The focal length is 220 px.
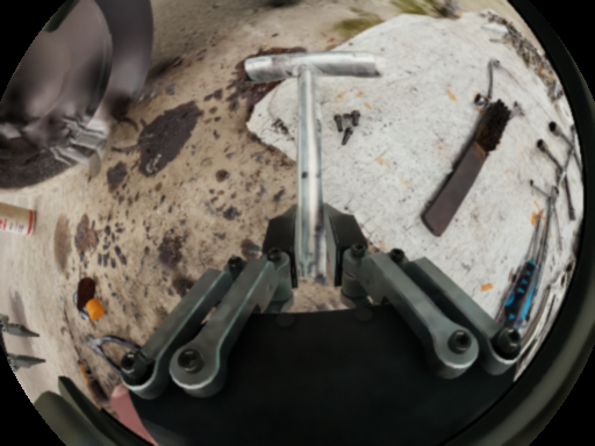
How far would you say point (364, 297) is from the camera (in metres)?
0.08

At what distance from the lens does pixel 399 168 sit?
0.21 metres

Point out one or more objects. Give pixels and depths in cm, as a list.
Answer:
- blue black screwdriver (522, 288): 15.8 cm
- wire brush (471, 158): 19.4 cm

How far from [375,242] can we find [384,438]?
7.45 inches

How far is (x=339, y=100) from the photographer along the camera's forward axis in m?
0.23

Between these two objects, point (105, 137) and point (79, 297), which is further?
point (105, 137)

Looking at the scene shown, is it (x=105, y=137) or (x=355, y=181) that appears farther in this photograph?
(x=105, y=137)

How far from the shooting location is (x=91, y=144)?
246mm

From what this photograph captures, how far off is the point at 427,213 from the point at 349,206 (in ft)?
0.26

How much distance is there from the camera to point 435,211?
18.8 cm

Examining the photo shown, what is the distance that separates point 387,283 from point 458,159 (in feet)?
0.76

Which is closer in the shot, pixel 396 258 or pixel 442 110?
pixel 396 258

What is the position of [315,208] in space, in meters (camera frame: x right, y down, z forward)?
(0.010, -0.008, 0.128)

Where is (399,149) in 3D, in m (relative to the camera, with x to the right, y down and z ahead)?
(0.110, -0.080, 0.213)

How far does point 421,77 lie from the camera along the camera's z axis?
225 mm

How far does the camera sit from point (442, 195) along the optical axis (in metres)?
0.19

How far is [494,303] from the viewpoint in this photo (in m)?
0.18

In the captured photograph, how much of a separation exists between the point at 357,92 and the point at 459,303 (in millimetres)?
259
